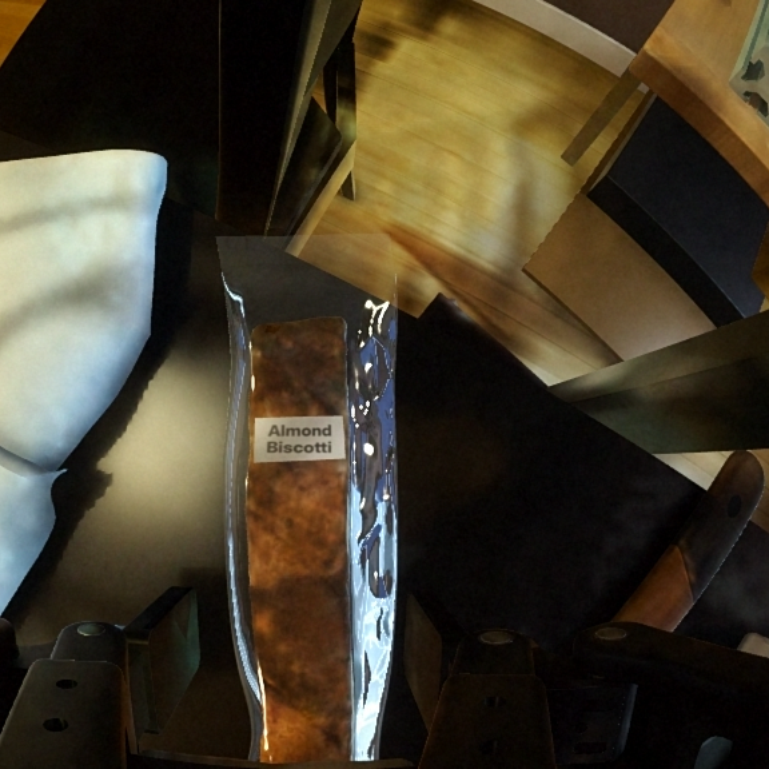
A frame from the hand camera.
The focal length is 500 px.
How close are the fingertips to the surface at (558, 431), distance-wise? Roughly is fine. The surface at (558, 431) is 0.09 m away.
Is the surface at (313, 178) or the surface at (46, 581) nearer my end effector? The surface at (46, 581) is closer.
